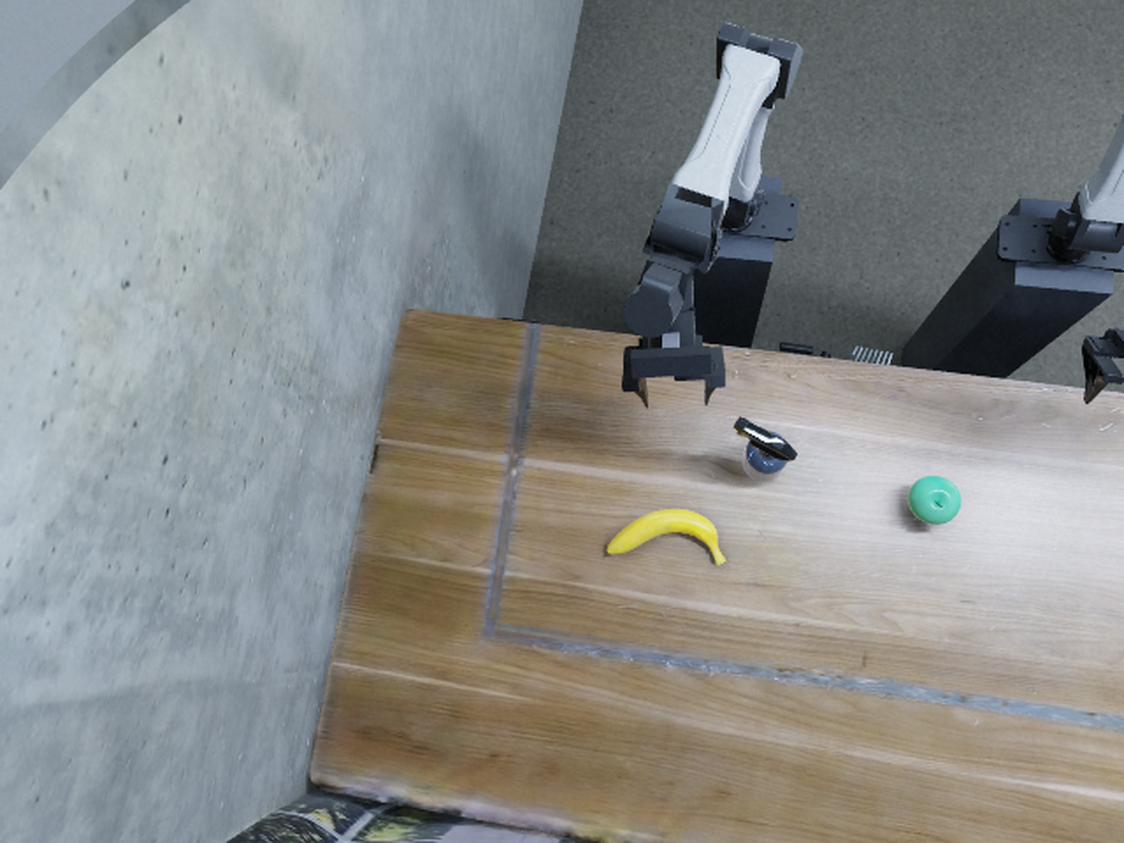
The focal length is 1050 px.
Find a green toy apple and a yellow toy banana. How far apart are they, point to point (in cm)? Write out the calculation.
Green toy apple: at (928, 506), depth ≈ 144.9 cm
Yellow toy banana: at (691, 522), depth ≈ 152.1 cm
Gap across the image ≈ 32.1 cm
Depth gap = 152.1 - 144.9 = 7.2 cm
Distance = √(gap across the image² + depth gap²) = √(32.1² + 7.2²) = 32.9 cm
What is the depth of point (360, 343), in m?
1.51
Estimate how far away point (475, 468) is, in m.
1.60
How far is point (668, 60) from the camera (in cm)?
265.7
